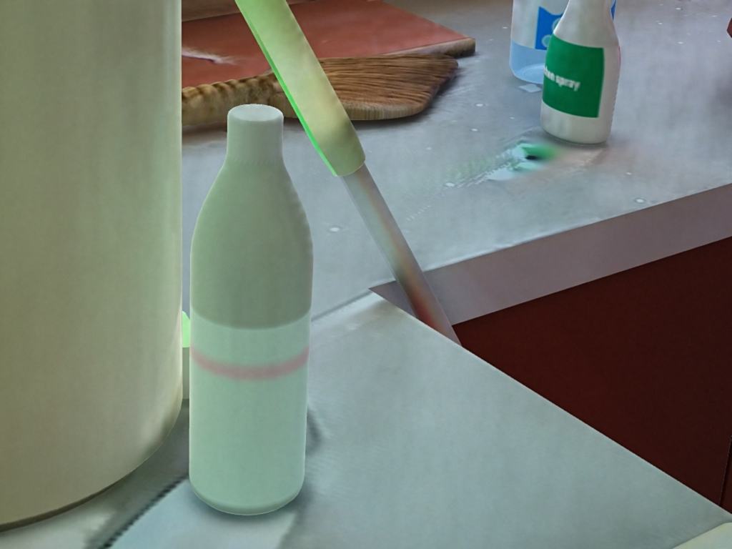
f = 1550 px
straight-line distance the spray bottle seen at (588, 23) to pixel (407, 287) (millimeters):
371
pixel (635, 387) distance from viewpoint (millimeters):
1401
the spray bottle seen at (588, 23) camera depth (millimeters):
1355
